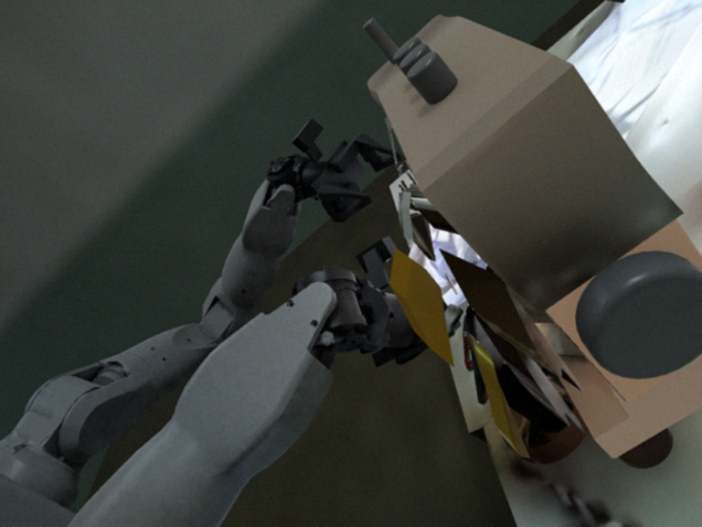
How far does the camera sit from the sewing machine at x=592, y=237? Roughly 13.8 inches
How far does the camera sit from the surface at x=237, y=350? Roughly 19.7 inches
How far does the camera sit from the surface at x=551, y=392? Roughly 14.6 inches
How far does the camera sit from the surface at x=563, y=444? Roughly 20.7 inches
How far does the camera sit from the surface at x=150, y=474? Roughly 18.5 inches
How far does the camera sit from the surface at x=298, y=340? Roughly 19.4 inches
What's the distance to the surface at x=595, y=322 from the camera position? Roughly 13.7 inches
